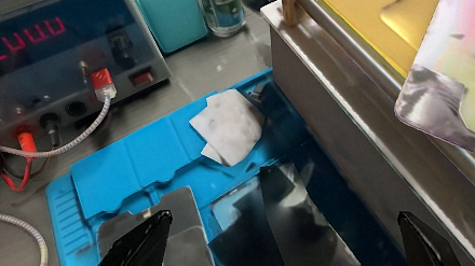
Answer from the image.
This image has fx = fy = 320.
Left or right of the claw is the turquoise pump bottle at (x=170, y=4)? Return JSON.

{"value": "left"}

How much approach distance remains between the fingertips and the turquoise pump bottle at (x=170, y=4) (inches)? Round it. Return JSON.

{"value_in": 8}

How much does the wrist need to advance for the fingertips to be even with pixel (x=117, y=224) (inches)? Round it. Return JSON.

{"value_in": 3}

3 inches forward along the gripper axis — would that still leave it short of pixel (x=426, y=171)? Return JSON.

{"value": false}

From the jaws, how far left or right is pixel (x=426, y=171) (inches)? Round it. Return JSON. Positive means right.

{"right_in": 3}

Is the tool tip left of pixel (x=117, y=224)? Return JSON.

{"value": false}

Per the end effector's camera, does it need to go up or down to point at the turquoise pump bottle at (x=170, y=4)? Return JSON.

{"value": "up"}

